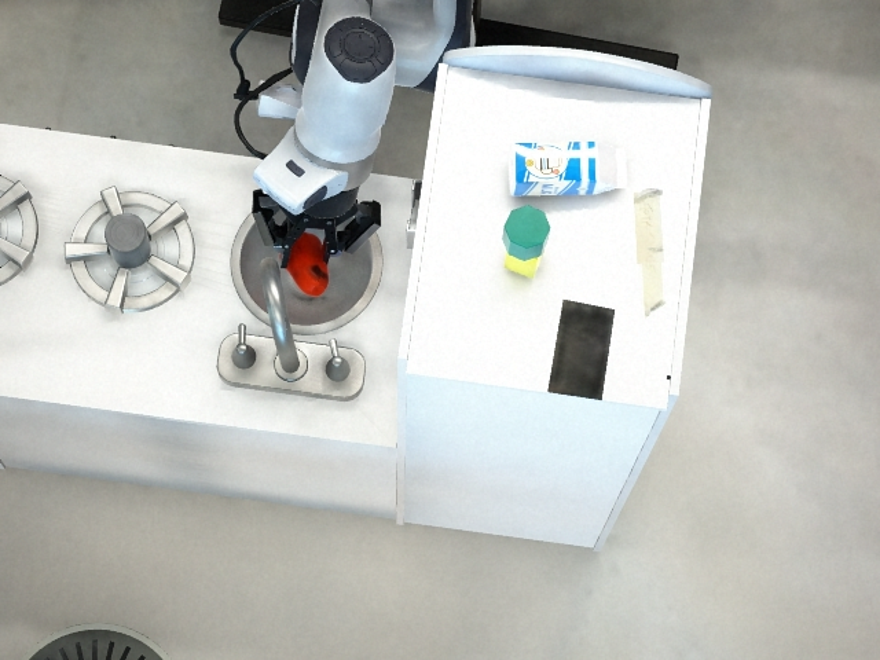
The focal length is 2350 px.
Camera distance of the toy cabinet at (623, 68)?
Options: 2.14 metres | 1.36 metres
2.14 metres
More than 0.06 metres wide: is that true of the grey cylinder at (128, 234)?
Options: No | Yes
No
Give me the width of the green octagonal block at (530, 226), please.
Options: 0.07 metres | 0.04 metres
0.04 metres
